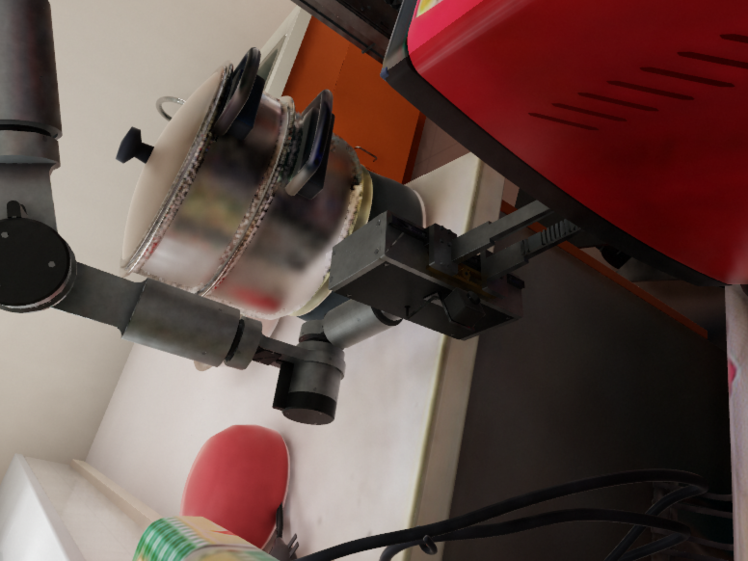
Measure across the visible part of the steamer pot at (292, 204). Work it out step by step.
Real size ≈ 26.9 cm
Opposite edges: (250, 316), (335, 118)
Size in the image = √((335 - 250)² + (316 - 118)²) = 215 px
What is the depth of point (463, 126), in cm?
28.4
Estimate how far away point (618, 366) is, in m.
0.871
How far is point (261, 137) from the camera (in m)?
0.620
